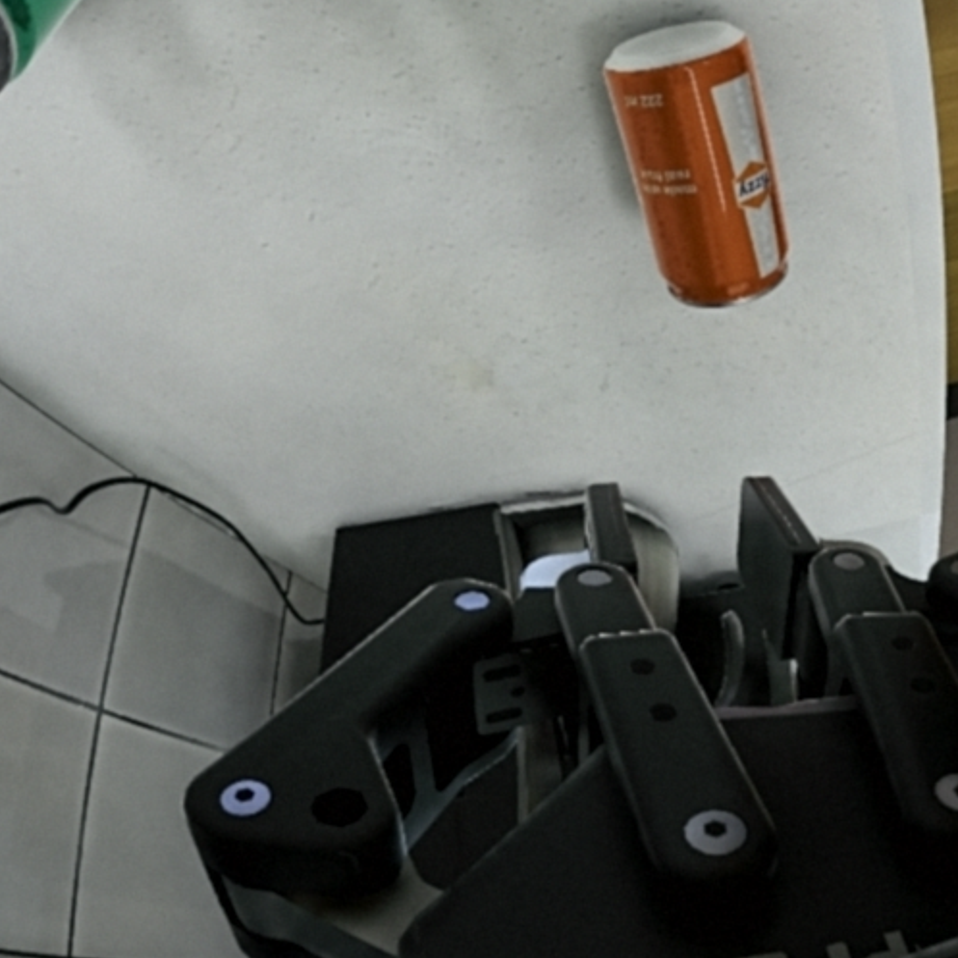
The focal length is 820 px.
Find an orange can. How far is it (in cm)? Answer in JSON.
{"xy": [725, 160], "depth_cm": 28.7}
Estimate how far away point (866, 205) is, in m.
0.389
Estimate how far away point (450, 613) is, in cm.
11.1
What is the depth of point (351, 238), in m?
0.413
